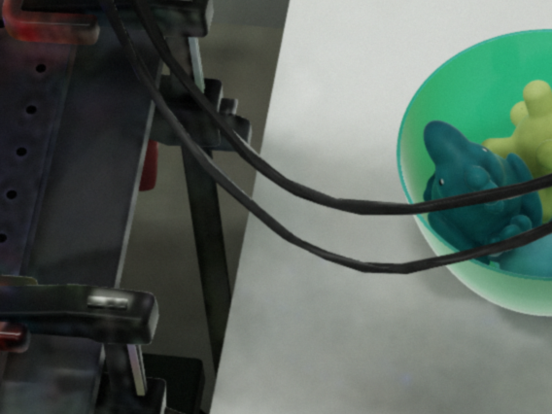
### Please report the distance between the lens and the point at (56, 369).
~1.5 m

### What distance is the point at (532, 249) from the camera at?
~1.6 m

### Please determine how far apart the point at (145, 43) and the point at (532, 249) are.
~0.2 m

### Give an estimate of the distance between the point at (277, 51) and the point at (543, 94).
~0.9 m

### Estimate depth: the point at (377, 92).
~1.7 m

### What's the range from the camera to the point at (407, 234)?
~1.7 m

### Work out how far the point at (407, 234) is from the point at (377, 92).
~0.1 m

